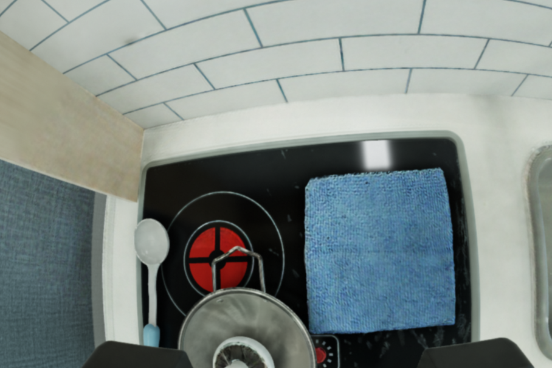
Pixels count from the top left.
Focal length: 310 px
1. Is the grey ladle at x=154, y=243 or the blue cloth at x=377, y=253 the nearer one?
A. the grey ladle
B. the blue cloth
B.
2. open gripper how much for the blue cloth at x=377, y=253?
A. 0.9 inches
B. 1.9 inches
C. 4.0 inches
C.
